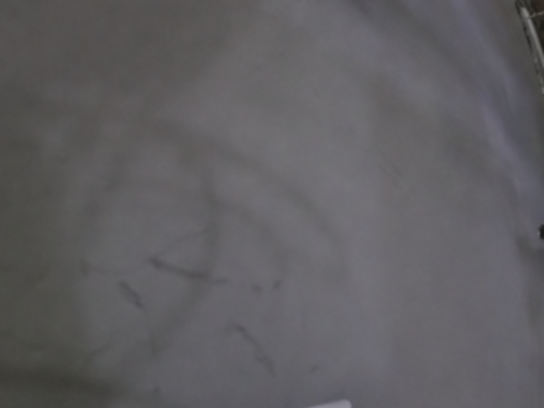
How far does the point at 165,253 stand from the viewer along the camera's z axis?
0.12m

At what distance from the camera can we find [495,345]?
0.27 meters

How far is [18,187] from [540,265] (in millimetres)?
548

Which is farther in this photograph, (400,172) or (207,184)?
(400,172)

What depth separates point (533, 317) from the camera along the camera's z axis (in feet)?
1.17

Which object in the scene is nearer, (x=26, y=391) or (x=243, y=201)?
(x=26, y=391)

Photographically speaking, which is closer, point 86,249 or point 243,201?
point 86,249

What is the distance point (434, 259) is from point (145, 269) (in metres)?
0.18

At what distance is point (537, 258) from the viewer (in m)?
0.42

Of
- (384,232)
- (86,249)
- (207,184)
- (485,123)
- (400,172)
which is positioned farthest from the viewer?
(485,123)

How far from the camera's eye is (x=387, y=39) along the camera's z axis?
0.849 feet

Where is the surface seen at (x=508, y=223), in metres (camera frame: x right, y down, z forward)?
(0.250, 0.016, 0.352)

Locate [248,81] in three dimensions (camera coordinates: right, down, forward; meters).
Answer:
(-0.012, -0.053, 0.163)

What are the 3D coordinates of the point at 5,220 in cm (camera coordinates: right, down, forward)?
(-7.6, 0.2, 9.2)

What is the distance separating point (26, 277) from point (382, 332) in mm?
157

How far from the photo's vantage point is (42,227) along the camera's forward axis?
98 millimetres

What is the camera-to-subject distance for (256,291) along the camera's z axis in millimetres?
139

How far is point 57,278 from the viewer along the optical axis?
9.7cm

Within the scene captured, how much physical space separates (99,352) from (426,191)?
21.5 cm

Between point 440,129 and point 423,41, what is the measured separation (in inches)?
3.62

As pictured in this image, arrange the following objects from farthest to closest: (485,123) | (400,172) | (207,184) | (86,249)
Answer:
(485,123) → (400,172) → (207,184) → (86,249)

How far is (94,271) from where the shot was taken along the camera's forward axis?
10.5cm

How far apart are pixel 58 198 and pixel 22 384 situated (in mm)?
53
